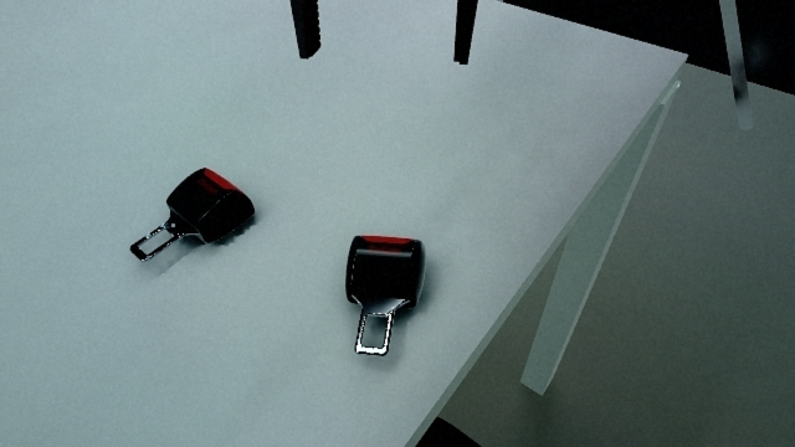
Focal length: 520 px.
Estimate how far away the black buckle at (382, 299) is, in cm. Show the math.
True span ≈ 8.0 cm
Opposite edges: (377, 356), (388, 237)
Span in the image = √((388 − 377)² + (356 − 237)²) = 120 px
Distance from the camera = focal length × true span ÷ span in the image = 520 × 8.0 ÷ 120 = 34.7 cm
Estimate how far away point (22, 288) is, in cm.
37.3
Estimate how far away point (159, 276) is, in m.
0.376
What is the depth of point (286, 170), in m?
0.445
